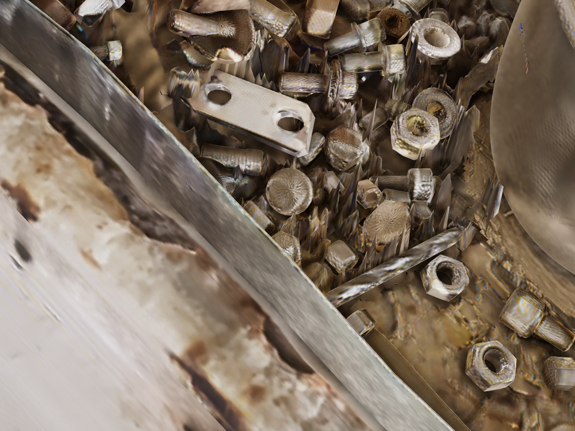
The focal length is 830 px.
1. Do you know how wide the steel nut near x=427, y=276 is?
16 mm.
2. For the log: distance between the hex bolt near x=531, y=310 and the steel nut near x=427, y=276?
35 mm.
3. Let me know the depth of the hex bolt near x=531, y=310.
269 mm.
